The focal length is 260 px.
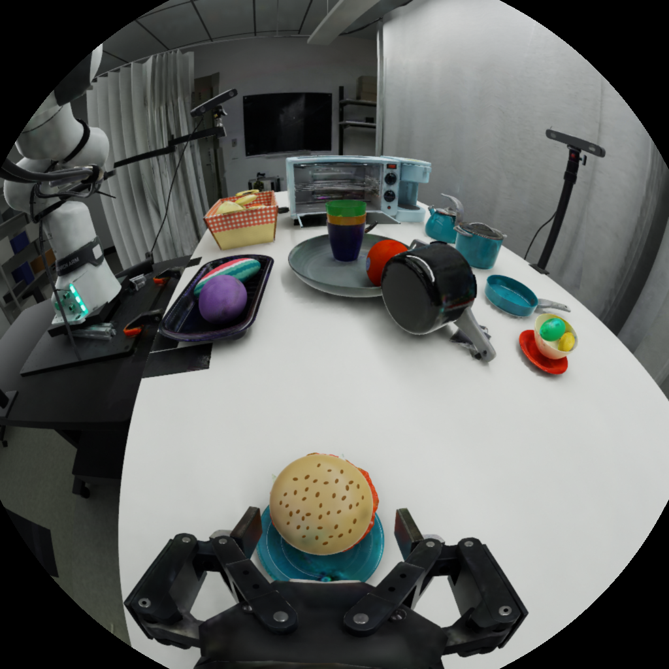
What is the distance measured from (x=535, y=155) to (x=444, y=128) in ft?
2.09

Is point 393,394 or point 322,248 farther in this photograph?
point 322,248

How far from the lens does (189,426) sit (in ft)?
0.76

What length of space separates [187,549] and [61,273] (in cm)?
58.9

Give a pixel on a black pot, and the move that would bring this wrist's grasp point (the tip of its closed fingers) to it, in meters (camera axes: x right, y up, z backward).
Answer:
[431, 279], offset (0.112, 0.182, -0.124)

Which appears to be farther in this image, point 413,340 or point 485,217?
point 485,217

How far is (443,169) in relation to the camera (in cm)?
125.4

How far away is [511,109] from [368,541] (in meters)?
1.55

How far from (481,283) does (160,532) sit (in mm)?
629

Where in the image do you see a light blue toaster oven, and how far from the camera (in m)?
(391,179), 0.633 m

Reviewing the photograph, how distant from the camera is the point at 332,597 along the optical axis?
61 millimetres

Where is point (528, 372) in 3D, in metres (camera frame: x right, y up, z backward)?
(0.271, -0.052, -0.285)

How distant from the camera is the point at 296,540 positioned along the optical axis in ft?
0.37

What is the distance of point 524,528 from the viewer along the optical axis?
0.14m

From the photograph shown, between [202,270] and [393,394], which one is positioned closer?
[393,394]

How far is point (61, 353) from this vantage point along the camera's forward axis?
350 millimetres

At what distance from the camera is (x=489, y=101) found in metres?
0.74

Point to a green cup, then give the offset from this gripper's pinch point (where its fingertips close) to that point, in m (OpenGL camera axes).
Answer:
(346, 208), offset (0.025, 0.341, -0.271)

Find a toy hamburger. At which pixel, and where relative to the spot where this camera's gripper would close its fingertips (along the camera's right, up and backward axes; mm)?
[334, 488], offset (4, 32, 14)

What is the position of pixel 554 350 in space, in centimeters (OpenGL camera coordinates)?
(30.7, -2.2, -26.5)

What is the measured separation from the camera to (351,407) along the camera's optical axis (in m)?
0.26

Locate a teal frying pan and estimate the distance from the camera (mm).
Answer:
(518, 297), 426 mm
